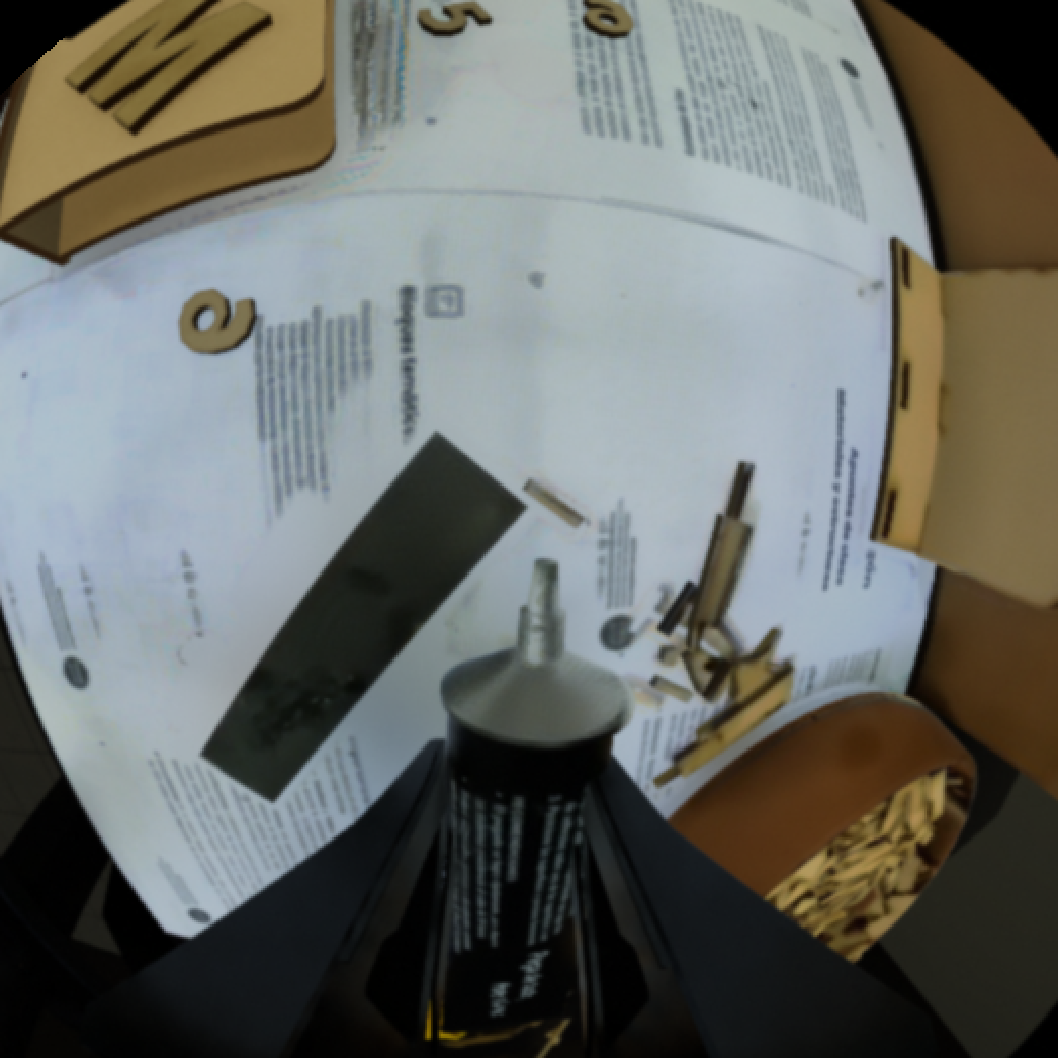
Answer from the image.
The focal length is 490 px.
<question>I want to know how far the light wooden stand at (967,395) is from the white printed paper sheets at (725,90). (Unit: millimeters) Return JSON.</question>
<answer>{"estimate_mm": 116}</answer>
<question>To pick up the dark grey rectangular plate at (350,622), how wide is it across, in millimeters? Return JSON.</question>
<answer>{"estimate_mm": 23}</answer>
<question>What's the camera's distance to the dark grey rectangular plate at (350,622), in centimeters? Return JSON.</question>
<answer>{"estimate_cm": 10.0}</answer>
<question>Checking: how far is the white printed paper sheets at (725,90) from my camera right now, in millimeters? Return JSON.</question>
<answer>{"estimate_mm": 72}</answer>
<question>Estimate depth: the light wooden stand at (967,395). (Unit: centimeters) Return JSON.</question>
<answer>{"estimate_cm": 9.9}</answer>
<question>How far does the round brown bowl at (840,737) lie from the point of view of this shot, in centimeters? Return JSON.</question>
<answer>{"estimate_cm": 11.0}</answer>
